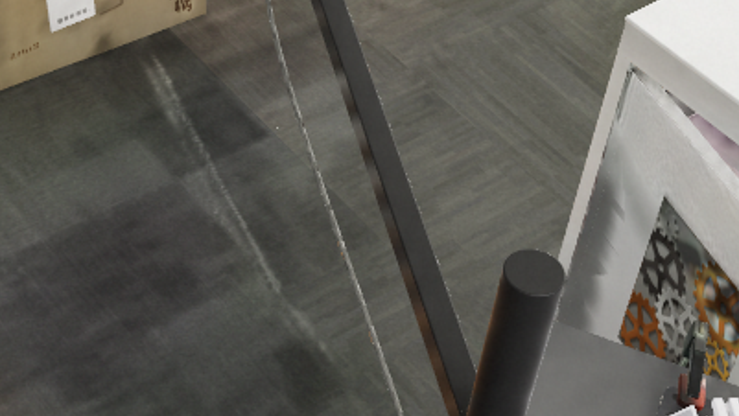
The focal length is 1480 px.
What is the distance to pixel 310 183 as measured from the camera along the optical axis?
3004 mm

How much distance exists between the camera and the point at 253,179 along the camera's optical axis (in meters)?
2.996

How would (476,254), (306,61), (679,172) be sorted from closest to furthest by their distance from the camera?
1. (679,172)
2. (476,254)
3. (306,61)

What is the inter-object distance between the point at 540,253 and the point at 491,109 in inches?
96.58

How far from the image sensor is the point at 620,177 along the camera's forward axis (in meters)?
1.881

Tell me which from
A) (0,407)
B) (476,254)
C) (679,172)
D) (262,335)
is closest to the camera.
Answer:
(679,172)

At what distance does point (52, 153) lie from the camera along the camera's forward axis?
299.1 centimetres

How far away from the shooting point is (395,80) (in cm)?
324.9

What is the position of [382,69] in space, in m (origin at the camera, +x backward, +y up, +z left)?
(-3.271, 0.306, -0.028)

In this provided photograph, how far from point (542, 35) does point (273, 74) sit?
0.638 metres

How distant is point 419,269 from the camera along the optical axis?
3.189ft

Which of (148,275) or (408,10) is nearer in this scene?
(148,275)

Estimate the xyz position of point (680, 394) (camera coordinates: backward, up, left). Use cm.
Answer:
(-150.7, -19.0, -31.6)

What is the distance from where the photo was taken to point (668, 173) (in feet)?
5.831

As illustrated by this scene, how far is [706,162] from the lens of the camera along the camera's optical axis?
169.7 cm

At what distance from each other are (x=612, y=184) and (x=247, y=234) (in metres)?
1.132

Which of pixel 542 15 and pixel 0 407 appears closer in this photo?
pixel 0 407

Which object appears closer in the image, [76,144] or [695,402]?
[695,402]

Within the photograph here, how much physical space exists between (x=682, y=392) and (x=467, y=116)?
1726mm

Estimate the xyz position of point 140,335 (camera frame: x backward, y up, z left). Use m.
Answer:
(-2.690, -0.234, 0.417)

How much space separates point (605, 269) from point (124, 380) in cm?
101.3

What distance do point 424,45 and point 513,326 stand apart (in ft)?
8.533

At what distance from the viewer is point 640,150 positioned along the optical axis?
5.976 ft
